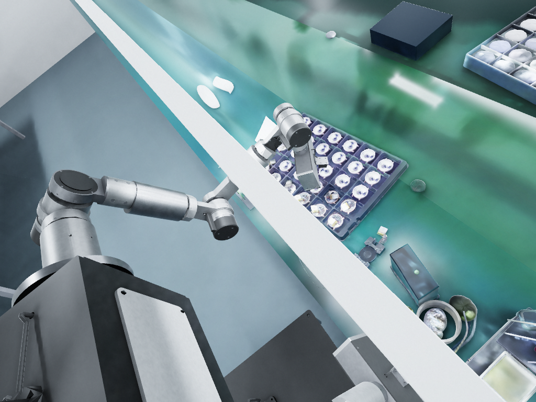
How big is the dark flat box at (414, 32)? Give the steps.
Physical span ≈ 23.8 cm
Opposite edges: (377, 22), (440, 39)
Span in pixels = sqrt((440 - 377)^2 + (39 - 22)^2) = 65 px
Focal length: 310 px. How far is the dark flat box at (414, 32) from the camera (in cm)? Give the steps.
Distance from the camera = focal length * physical span / span in pixels = 310 * 23.8 / 65 = 113.5 cm
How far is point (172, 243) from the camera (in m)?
2.136
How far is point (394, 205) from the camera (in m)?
0.893
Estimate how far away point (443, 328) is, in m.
0.687
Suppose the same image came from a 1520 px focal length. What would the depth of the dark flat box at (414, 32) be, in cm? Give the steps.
Distance from the camera = focal length * physical span / span in pixels = 1520 * 23.8 / 65 = 556.6 cm
